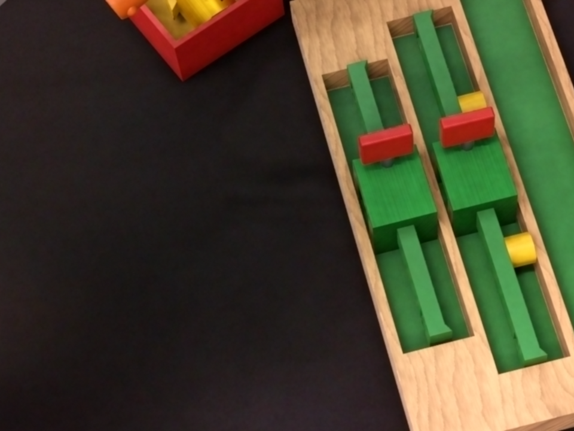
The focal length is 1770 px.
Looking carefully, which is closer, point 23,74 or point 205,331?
point 205,331

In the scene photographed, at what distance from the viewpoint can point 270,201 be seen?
833 mm

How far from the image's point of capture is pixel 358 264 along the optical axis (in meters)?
0.814

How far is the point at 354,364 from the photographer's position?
2.598ft

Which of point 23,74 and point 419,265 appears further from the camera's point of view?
point 23,74

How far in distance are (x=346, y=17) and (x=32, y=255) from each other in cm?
18.9

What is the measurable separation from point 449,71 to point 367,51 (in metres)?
0.042

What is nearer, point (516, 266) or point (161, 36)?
point (516, 266)

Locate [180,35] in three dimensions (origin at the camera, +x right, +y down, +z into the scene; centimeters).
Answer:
(-5.3, -8.9, 87.5)

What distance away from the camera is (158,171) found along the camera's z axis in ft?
2.773

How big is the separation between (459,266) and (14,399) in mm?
209

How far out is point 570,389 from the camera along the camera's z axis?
0.759m

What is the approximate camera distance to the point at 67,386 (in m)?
0.799

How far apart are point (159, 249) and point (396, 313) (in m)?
0.116

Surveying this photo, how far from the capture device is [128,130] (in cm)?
85.7

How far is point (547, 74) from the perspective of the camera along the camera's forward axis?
84.8cm

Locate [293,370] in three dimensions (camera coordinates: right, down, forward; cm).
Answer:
(0.3, 6.9, 79.3)
